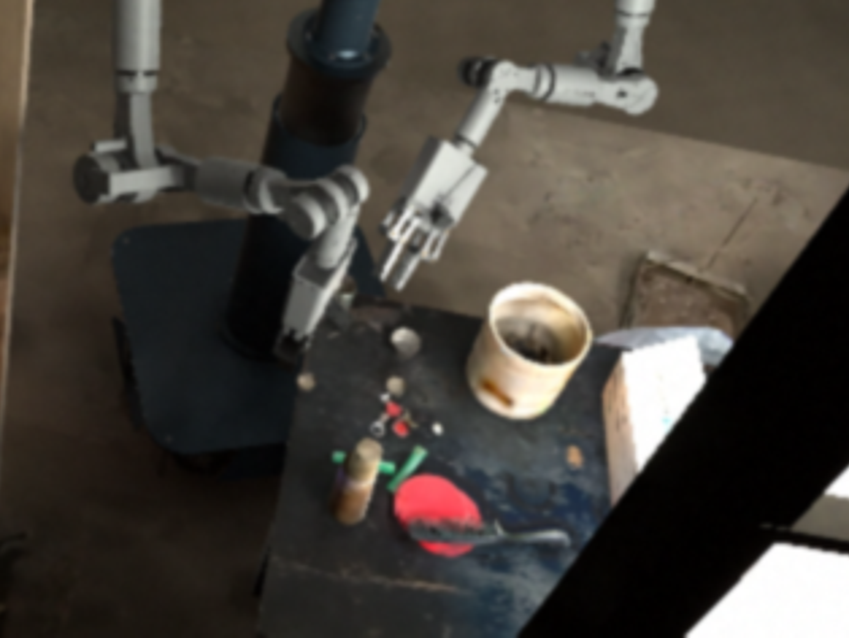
Q: Would you say the weathered round container at (552, 331) is wider than 0.2 feet? Write 1 for yes and 0 for no.
A: 1
Q: distance from the black comb at (552, 536) to the weathered round container at (552, 331)? Roughly is fine. Write numbers in words.
A: One foot.
Q: Compute the depth of the red disc at (425, 493) in camera coordinates. Roughly is fine. Write numbers in words.
A: Six feet.
